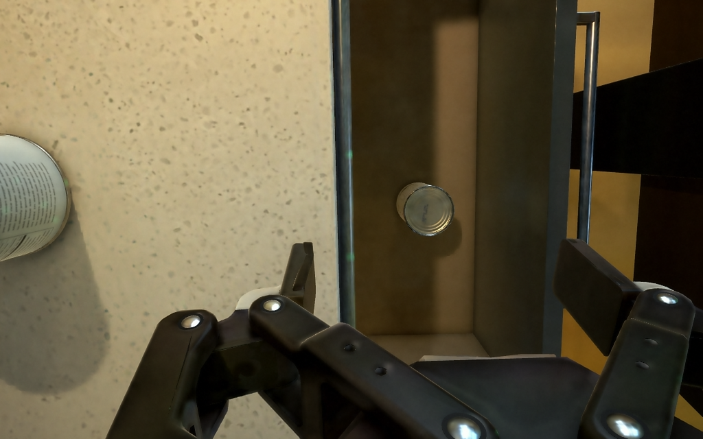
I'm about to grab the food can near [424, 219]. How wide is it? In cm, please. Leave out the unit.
7.4

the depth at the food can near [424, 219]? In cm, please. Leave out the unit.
66.9

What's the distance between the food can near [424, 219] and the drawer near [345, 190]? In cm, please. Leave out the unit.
33.6

